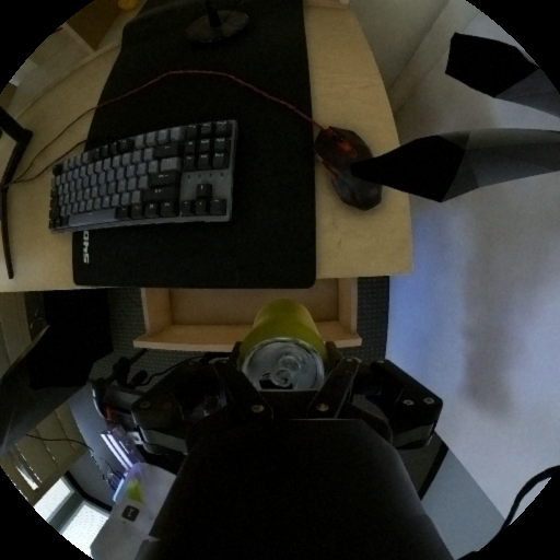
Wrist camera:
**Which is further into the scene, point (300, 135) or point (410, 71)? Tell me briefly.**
That would be point (410, 71).

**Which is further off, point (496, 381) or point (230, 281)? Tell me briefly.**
Point (496, 381).

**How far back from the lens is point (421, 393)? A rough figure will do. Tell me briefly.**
9 cm.

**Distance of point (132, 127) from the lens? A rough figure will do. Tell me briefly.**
The camera is 26 cm from point (132, 127).

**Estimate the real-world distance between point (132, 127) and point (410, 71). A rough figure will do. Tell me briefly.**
That's roughly 104 cm.

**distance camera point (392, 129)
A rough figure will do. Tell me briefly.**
Roughly 26 cm from the viewpoint.

